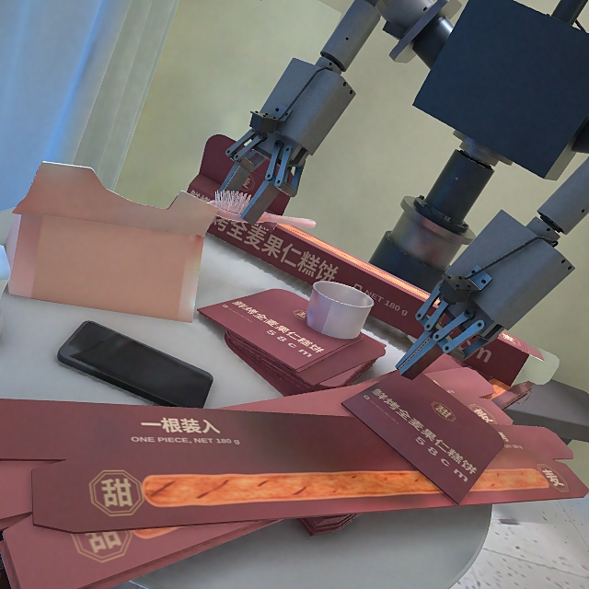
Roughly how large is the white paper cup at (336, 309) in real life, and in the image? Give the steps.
Actual size ≈ 8.0 cm
Edges: (308, 303), (366, 317)
Apparent size = √((366 − 308)² + (317 − 303)²) = 60 px
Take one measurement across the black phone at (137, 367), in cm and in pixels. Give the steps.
Actual size ≈ 14.6 cm
Edges: (69, 338), (206, 398)
Apparent size = √((206 − 69)² + (398 − 338)²) = 150 px
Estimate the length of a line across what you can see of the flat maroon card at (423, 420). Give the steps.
Actual size ≈ 15.4 cm
Edges: (377, 381), (483, 472)
Apparent size = √((483 − 377)² + (472 − 381)²) = 140 px
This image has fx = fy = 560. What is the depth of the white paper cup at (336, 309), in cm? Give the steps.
Distance = focal length × actual size / apparent size = 560 × 8.0 / 60 = 74.7 cm
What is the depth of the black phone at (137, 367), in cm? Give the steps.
Distance = focal length × actual size / apparent size = 560 × 14.6 / 150 = 54.5 cm
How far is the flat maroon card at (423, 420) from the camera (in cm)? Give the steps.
Distance = focal length × actual size / apparent size = 560 × 15.4 / 140 = 61.6 cm
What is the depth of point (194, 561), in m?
0.414
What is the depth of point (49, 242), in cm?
58.7
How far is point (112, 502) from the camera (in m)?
0.380
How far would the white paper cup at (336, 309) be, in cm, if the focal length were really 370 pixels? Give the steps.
Distance = focal length × actual size / apparent size = 370 × 8.0 / 60 = 49.3 cm
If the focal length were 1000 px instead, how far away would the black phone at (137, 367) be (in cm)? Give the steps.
Distance = focal length × actual size / apparent size = 1000 × 14.6 / 150 = 97.3 cm
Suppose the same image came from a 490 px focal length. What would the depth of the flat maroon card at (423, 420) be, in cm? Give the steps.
Distance = focal length × actual size / apparent size = 490 × 15.4 / 140 = 53.9 cm
